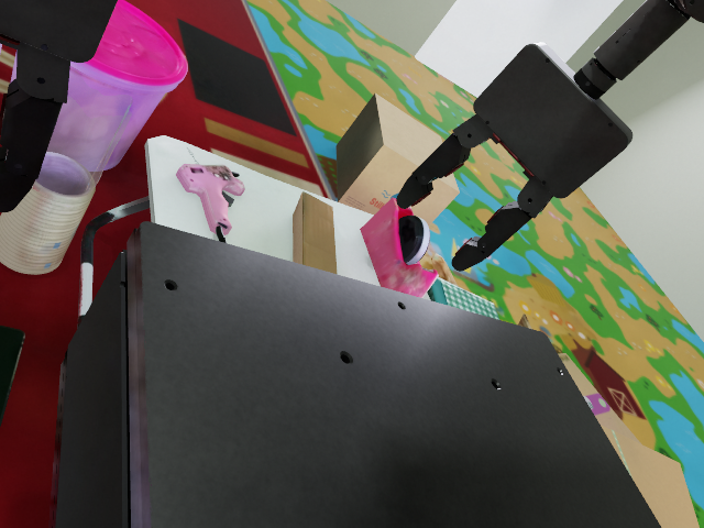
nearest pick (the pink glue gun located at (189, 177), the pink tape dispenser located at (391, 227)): pink glue gun
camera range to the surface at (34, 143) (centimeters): 49.2
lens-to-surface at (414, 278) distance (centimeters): 90.7
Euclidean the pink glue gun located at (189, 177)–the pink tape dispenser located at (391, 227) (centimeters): 34.9
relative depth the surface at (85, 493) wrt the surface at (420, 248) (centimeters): -57.4
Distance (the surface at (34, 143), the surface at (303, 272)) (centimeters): 25.8
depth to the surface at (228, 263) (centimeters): 44.5
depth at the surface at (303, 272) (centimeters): 49.6
